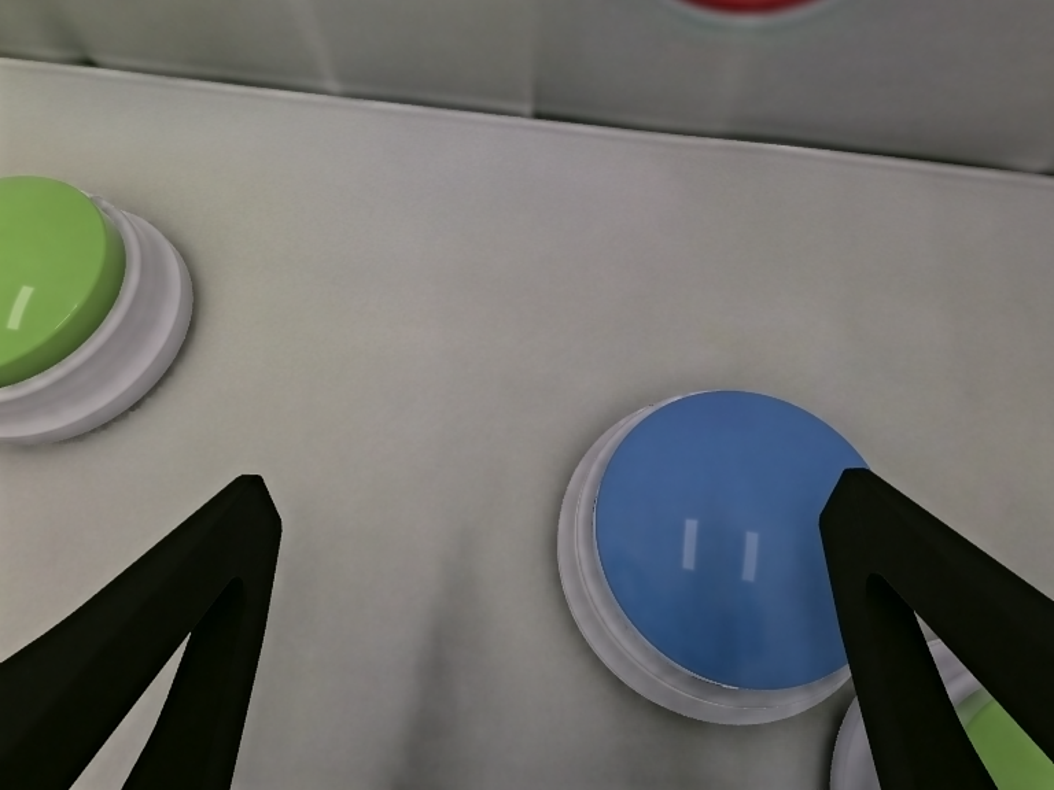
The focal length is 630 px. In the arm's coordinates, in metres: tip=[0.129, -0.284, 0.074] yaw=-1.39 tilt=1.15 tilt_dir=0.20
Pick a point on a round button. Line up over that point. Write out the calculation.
Round button: pixel (748, 472)
Where the gripper would land: (549, 568)
Offset right in the image ~ 0.046 m
Offset up in the image ~ 0.016 m
Image right, in the arm's axes = (cos(yaw), sin(yaw)) = (cos(-1.39), sin(-1.39)) = (0.180, -0.984)
Image up, in the arm's axes = (-sin(yaw), cos(yaw)) = (0.984, 0.180)
Move = offset right * image right + offset up * image up = 0.046 * (0.180, -0.984) + 0.016 * (0.984, 0.180) = (0.024, -0.042) m
New position = tip + move = (0.129, -0.284) + (0.024, -0.042) = (0.153, -0.326) m
Length of the move = sqrt(0.024**2 + (-0.042)**2) = 0.048 m
Already lined up (within 0.02 m)? 0.048 >= 0.02, so no
